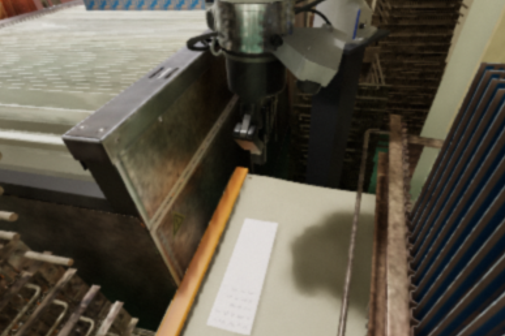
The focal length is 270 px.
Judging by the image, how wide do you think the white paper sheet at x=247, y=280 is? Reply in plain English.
To fit around the white paper sheet at x=247, y=280, the fingers should spread 6.8 centimetres.
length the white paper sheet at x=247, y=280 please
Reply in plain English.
The overall length of the white paper sheet at x=247, y=280 works out to 20.8 centimetres.
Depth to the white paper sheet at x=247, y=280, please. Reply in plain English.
The camera depth at the white paper sheet at x=247, y=280 is 47.4 centimetres.
